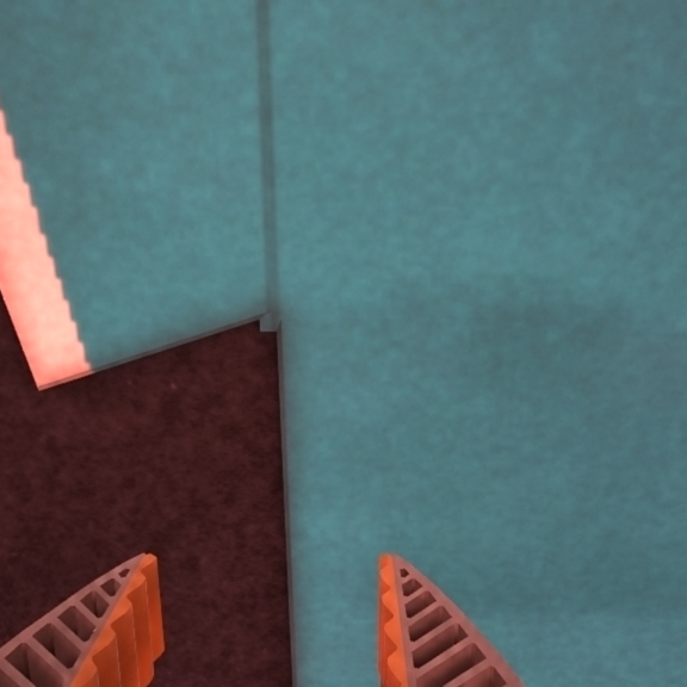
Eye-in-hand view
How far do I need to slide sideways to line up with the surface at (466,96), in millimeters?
33 millimeters to the right
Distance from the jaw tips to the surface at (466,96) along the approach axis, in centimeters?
4.1 centimeters
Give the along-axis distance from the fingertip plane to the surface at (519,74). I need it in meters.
0.041 meters
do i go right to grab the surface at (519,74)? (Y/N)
Y
